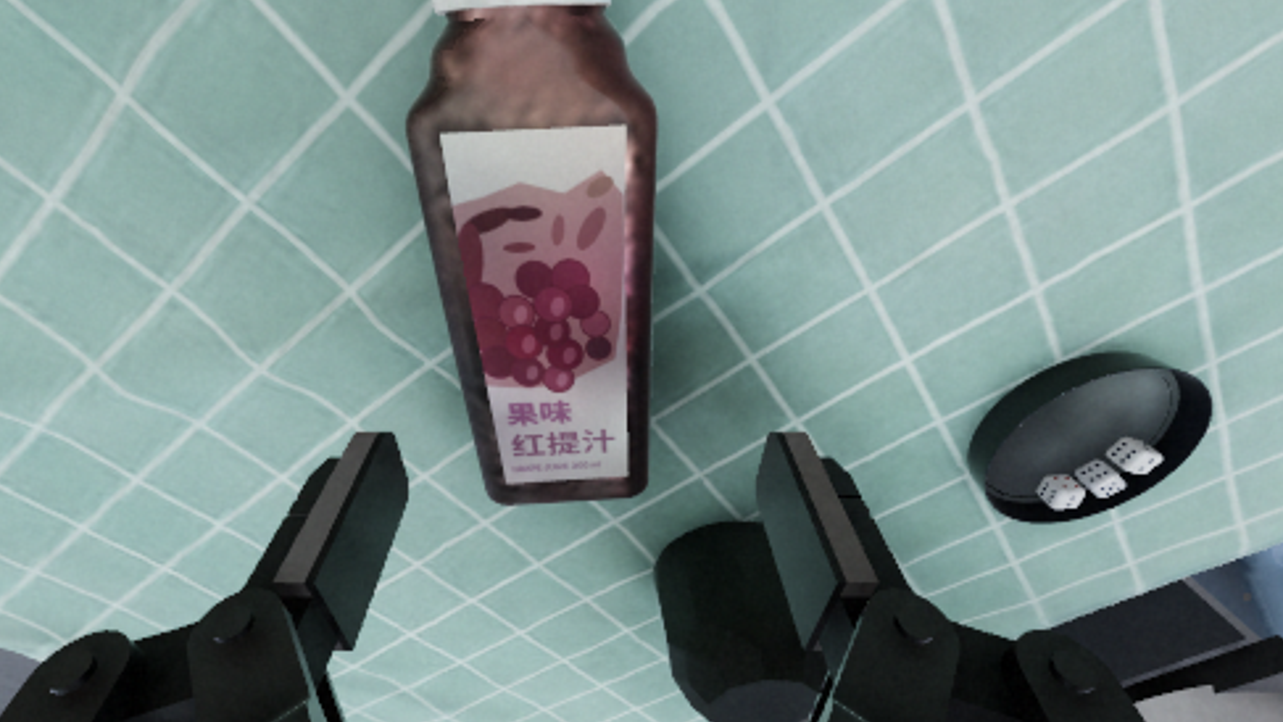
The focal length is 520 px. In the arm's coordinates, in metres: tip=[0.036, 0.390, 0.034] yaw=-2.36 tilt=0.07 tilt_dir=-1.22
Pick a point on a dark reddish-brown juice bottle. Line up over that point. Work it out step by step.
Dark reddish-brown juice bottle: pixel (544, 333)
Going straight down, the gripper lands at: (581, 363)
Gap right in the picture: about -0.010 m
Gap up in the picture: about 0.010 m
Picture right, in the arm's axes = (cos(yaw), sin(yaw)) = (cos(-2.36), sin(-2.36)) = (-0.710, -0.704)
Picture up, in the arm's axes = (-sin(yaw), cos(yaw)) = (0.704, -0.710)
Move = gap right * picture right + gap up * picture up = -0.010 * (-0.710, -0.704) + 0.010 * (0.704, -0.710) = (0.014, 0.000) m
New position = tip + move = (0.036, 0.390) + (0.014, 0.000) = (0.050, 0.390) m
Length of the move = sqrt(0.014^2 + 0.000^2) = 0.014 m
Lined up already (within 0.02 m)? 0.014 < 0.02, so yes
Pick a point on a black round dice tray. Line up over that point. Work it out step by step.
Black round dice tray: pixel (1007, 472)
Going straight down, the gripper lands at: (581, 363)
Gap right in the picture: about 0.188 m
Gap up in the picture: about -0.082 m
Picture right, in the arm's axes = (cos(yaw), sin(yaw)) = (cos(-2.36), sin(-2.36)) = (-0.710, -0.704)
Picture up, in the arm's axes = (-sin(yaw), cos(yaw)) = (0.704, -0.710)
Move = gap right * picture right + gap up * picture up = 0.188 * (-0.710, -0.704) + (-0.082) * (0.704, -0.710) = (-0.191, -0.074) m
New position = tip + move = (0.036, 0.390) + (-0.191, -0.074) = (-0.155, 0.316) m
Length of the move = sqrt((-0.191)^2 + (-0.074)^2) = 0.205 m
Lined up already (within 0.02 m)? 0.205 >= 0.02, so no
